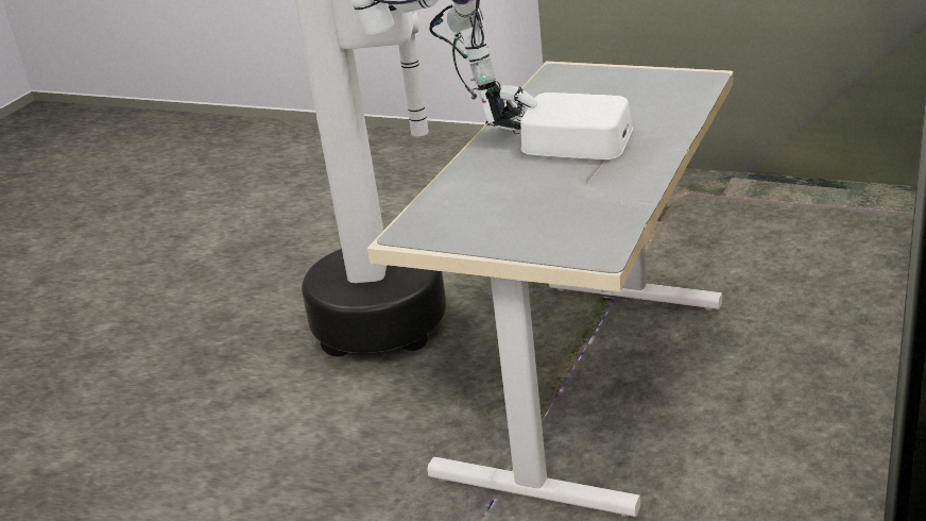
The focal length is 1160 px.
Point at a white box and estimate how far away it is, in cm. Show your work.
Position in the image: (585, 123)
Opposite edges: (521, 123), (632, 128)
Apparent size = sqrt((632 - 521)^2 + (128 - 123)^2) = 111 px
Actual size ≈ 30.1 cm
Distance = focal length * actual size / apparent size = 1160 * 30.1 / 111 = 314.6 cm
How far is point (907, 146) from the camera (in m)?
4.303
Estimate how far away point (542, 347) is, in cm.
365.4
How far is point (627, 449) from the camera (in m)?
3.198
